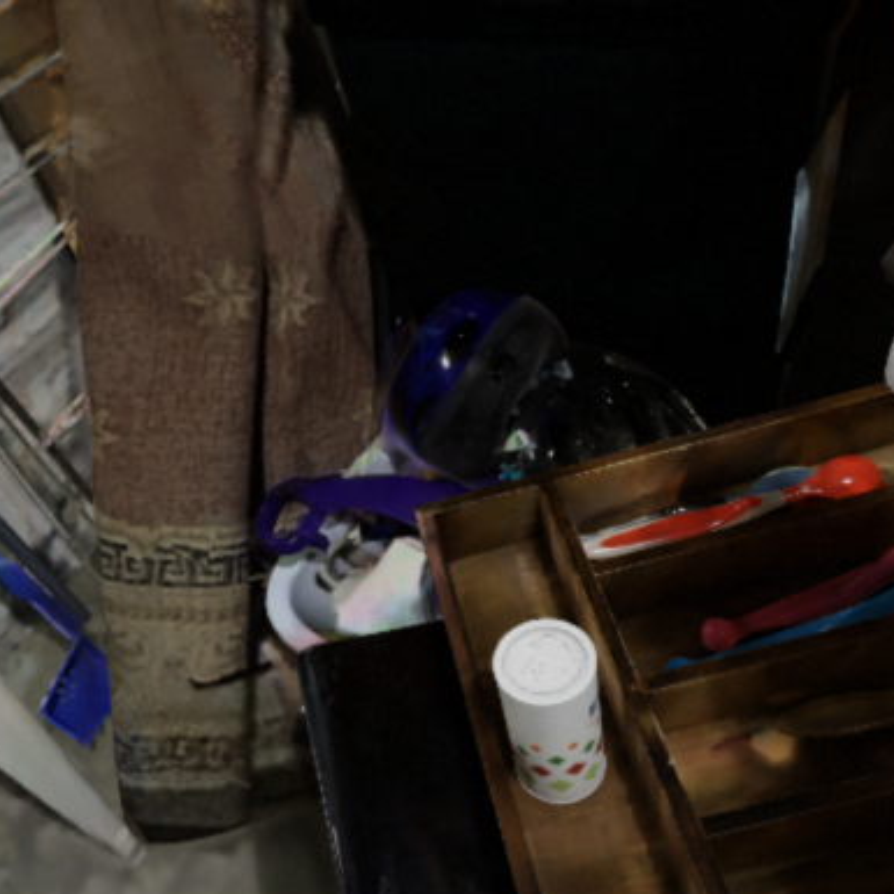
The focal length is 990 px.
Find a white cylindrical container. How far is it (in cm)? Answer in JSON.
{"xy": [565, 695], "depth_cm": 39.4}
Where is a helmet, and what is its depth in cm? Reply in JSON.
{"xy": [477, 361], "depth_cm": 95.5}
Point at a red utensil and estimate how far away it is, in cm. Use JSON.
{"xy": [809, 607], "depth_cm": 48.8}
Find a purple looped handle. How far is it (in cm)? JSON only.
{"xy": [393, 488], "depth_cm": 109.8}
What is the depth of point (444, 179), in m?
1.146
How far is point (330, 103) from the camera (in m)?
0.996
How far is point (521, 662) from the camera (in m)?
0.410
